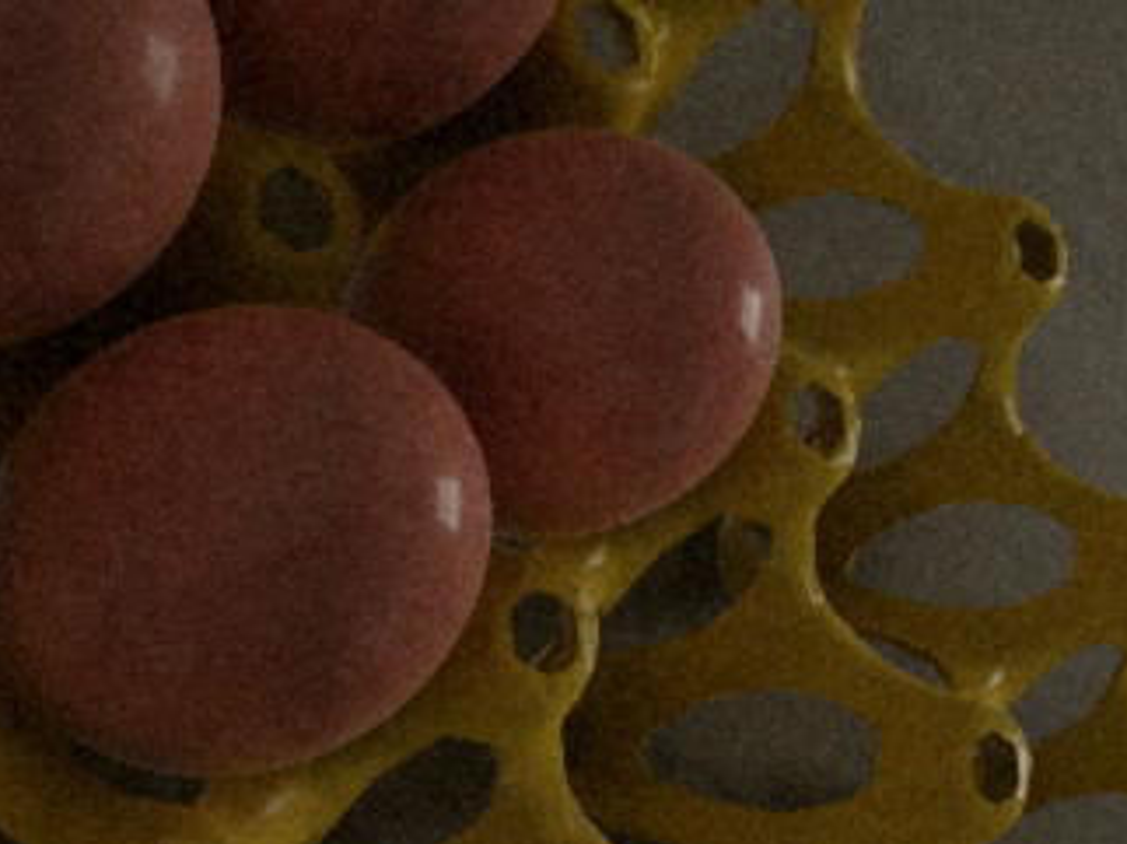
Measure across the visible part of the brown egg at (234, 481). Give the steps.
True size ≈ 4.2 cm
Edge pixels: (234, 305), (234, 776)
Size in the image = 776 - 305 = 471 px
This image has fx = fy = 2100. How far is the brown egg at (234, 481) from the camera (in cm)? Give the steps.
Distance from the camera = focal length * true size / size in the image = 2100 * 4.2 / 471 = 18.7 cm
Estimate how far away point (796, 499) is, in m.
0.241
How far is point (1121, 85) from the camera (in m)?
0.367
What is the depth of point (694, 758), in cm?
29.0
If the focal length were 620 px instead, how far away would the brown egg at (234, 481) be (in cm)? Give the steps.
Distance from the camera = focal length * true size / size in the image = 620 * 4.2 / 471 = 5.5 cm
